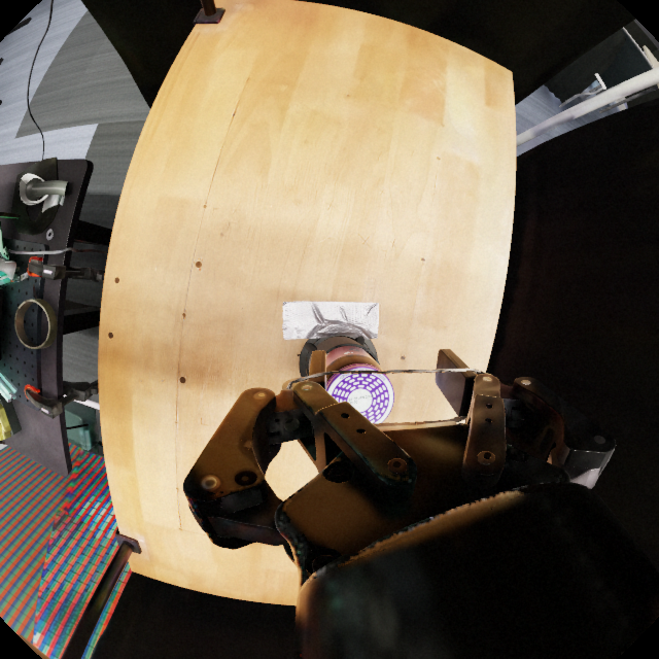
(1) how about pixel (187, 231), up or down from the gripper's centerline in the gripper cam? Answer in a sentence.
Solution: To aim directly at pixel (187, 231), the end effector must shift, in its own camera frame, up.
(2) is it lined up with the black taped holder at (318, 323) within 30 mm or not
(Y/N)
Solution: N.
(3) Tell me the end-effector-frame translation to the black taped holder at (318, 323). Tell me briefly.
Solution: Move 41 mm left, 44 mm down and 217 mm forward.
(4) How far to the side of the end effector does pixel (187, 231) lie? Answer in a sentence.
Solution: Laterally, pixel (187, 231) lies away from the gripper tips by 214 mm left.
